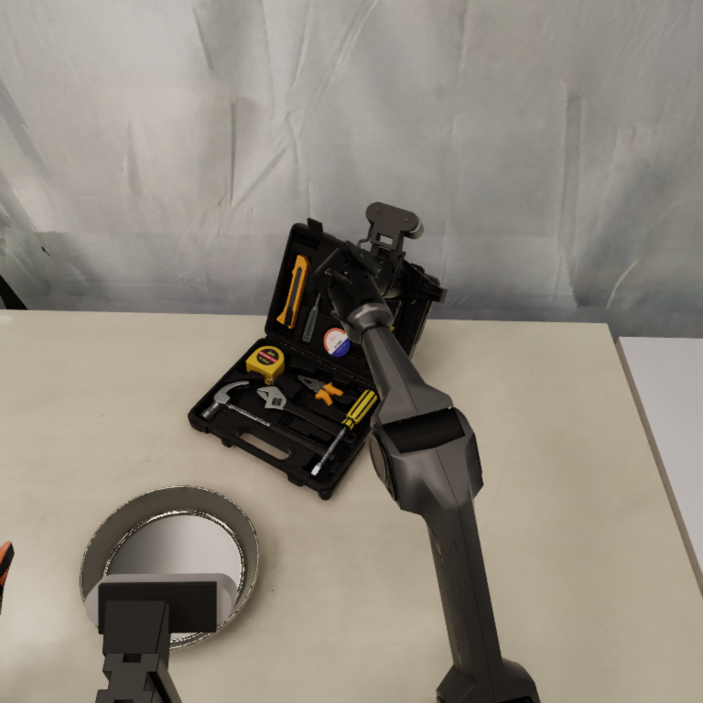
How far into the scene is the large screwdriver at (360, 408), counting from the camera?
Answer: 1.13m.
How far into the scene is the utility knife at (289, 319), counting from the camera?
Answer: 1.22m.
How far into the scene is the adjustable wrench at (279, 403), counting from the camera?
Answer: 1.16m.
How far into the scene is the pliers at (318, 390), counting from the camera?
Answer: 1.18m.
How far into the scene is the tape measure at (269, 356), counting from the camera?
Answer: 1.21m.
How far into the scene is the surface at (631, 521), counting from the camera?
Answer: 1.06m.
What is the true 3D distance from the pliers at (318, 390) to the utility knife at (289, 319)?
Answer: 0.13m.
